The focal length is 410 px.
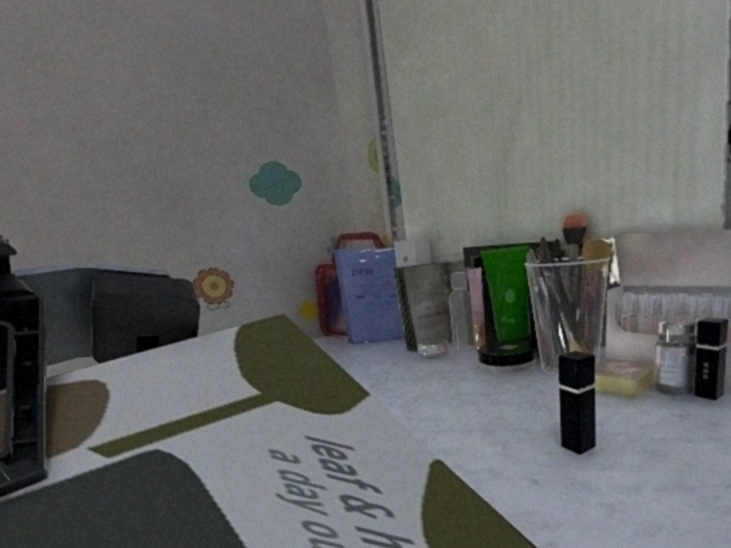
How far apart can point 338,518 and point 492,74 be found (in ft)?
1.996

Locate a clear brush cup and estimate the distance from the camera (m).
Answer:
[578, 287], 0.412 m

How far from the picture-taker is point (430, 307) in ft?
2.215

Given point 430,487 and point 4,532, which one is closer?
point 4,532

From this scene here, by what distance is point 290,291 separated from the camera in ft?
2.858

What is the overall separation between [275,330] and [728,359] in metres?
0.407

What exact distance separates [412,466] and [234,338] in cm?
12.5

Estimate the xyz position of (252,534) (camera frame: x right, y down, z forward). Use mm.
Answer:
(-34, 88, 140)

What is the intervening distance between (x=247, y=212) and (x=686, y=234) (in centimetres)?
70.1

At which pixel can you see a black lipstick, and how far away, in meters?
(582, 424), 0.264 meters

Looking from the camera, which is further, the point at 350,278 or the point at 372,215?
the point at 372,215

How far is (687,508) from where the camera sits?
0.602 ft

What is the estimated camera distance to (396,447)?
187 mm

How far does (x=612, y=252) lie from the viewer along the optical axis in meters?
0.463

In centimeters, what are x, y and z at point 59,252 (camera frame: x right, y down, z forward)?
(-37.8, -1.2, 69.8)

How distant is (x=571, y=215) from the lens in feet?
1.598

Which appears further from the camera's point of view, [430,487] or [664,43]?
[664,43]

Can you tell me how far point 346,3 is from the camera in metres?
0.890

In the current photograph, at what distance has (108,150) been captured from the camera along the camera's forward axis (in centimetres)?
73.8
